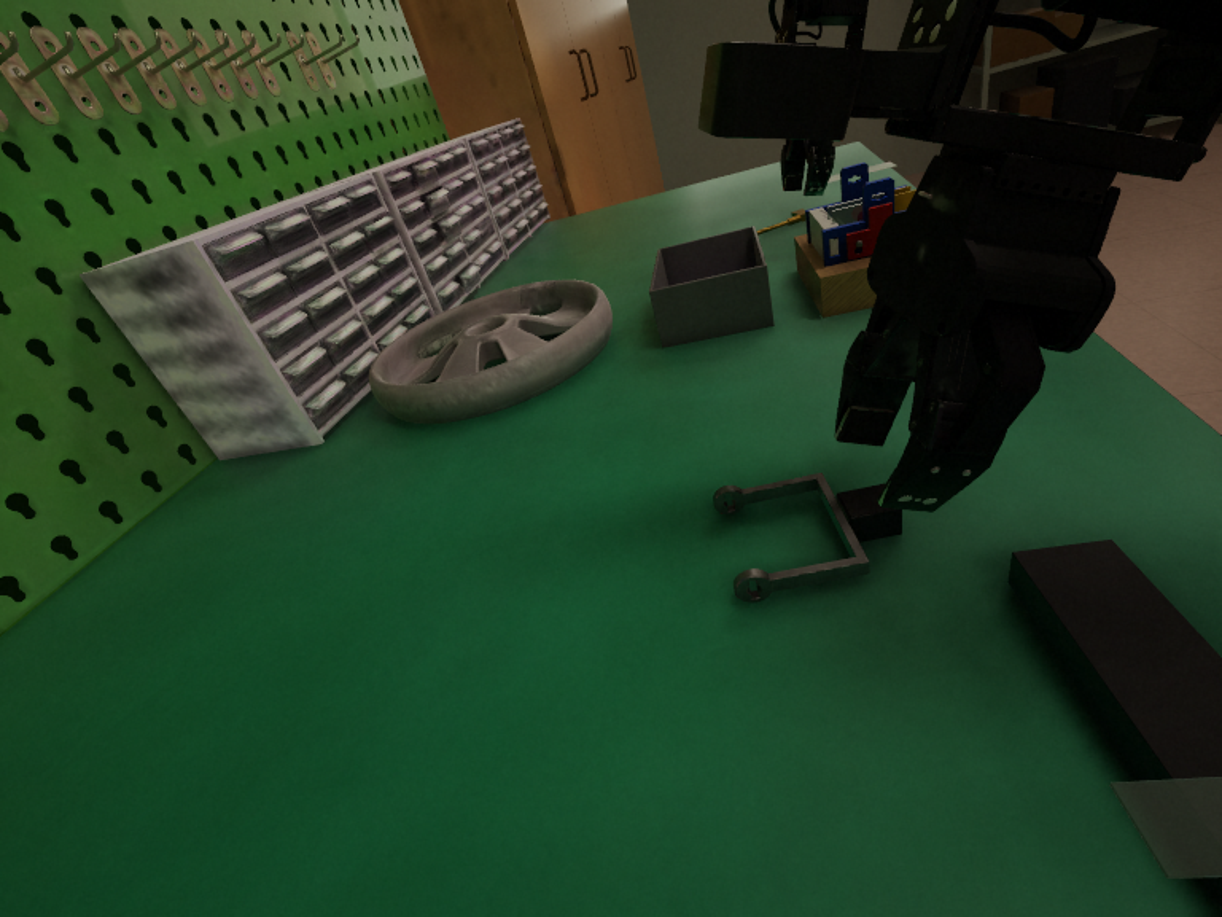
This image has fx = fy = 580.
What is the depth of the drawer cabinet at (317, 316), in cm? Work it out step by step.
Physical span ≈ 34.1 cm
Edge pixels: (155, 375), (418, 280)
Span in pixels = √((418 − 155)² + (375 − 280)²) = 280 px
Depth = focal length × physical span ÷ span in pixels = 580 × 34.1 ÷ 280 = 70.6 cm
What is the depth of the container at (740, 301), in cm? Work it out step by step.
Physical span ≈ 11.3 cm
Edge pixels: (651, 298), (768, 275)
Span in pixels = √((768 − 651)² + (298 − 275)²) = 119 px
Depth = focal length × physical span ÷ span in pixels = 580 × 11.3 ÷ 119 = 55.1 cm
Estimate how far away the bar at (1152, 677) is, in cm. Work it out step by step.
Physical span ≈ 9.9 cm
Edge pixels: (1064, 544), (1217, 776)
Span in pixels = √((1217 − 1064)² + (776 − 544)²) = 278 px
Depth = focal length × physical span ÷ span in pixels = 580 × 9.9 ÷ 278 = 20.7 cm
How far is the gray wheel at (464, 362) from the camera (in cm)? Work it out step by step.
Physical span ≈ 26.9 cm
Edge pixels: (373, 393), (612, 313)
Span in pixels = √((612 − 373)² + (393 − 313)²) = 252 px
Depth = focal length × physical span ÷ span in pixels = 580 × 26.9 ÷ 252 = 61.9 cm
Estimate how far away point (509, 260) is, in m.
1.16
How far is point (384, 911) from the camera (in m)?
0.23
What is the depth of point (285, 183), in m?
0.84
